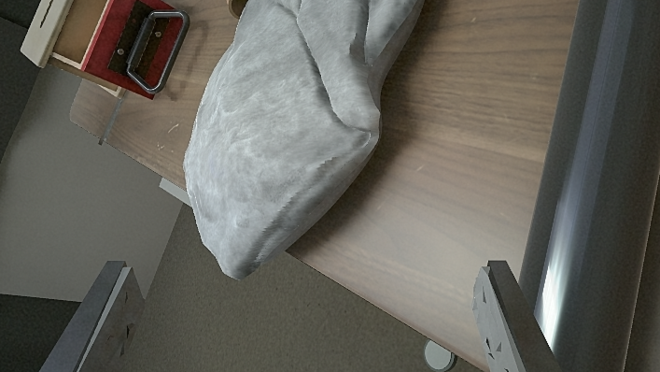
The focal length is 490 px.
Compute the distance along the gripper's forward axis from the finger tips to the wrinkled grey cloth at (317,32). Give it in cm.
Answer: 24.6 centimetres
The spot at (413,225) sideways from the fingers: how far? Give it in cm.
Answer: 5.6 centimetres right
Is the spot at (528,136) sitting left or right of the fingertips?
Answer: right
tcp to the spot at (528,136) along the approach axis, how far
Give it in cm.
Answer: 14.0 centimetres
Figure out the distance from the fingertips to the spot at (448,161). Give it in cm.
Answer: 18.7 centimetres
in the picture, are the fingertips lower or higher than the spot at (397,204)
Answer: lower
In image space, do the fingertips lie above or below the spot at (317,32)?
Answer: below
